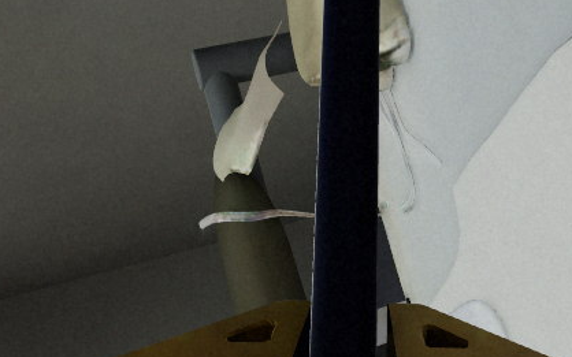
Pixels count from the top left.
In this image, the depth of the surface at (x=167, y=38) is roughly 1.75 metres.
In this image, the depth of the surface at (x=413, y=261) is roughly 0.70 metres.
In this image, the depth of the surface at (x=522, y=10) is roughly 0.41 metres.
In this image, the depth of the surface at (x=316, y=312) is roughly 0.07 metres.
In this image, the depth of the surface at (x=293, y=286) is roughly 0.75 metres.
In this image, the depth of the surface at (x=188, y=84) is roughly 1.98 metres.
Looking through the camera, the surface at (x=439, y=89) is about 0.54 metres away.
Going straight from the surface at (x=167, y=38) to the surface at (x=316, y=312) covers 1.74 metres.
